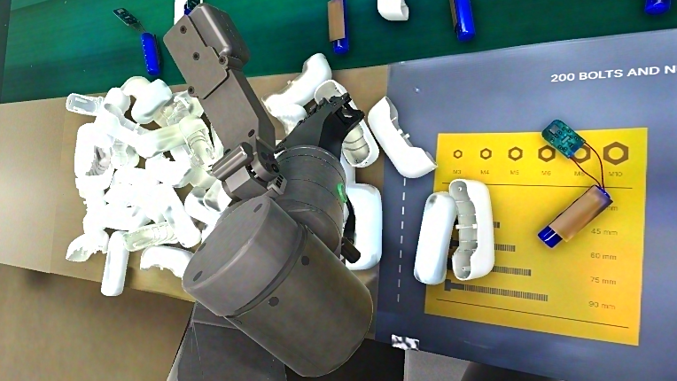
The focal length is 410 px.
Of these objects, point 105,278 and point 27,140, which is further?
point 27,140

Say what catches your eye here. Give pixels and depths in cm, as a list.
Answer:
- blue battery (557,228): 37.3 cm
- heaped white casing (107,121): 56.6 cm

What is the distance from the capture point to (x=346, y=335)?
0.628 ft

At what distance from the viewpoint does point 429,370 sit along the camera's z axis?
2.970 ft

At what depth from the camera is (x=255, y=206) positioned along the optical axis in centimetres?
19.8

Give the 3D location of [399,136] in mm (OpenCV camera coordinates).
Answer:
(64, -57, 435)

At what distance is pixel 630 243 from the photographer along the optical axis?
1.201 feet

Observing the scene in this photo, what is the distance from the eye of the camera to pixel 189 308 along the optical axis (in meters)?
1.57

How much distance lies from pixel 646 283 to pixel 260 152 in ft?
1.15

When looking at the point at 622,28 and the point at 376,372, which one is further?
the point at 376,372

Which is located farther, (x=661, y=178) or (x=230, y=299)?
(x=661, y=178)

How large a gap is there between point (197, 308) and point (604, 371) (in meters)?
0.36

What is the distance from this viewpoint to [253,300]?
174mm

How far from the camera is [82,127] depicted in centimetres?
65.9

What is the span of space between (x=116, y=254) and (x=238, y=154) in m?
0.48

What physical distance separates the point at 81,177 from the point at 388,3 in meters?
0.54

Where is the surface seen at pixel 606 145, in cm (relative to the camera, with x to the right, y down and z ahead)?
(24.6, -4.1, 37.9)

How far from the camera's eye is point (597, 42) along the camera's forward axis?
1.274 feet
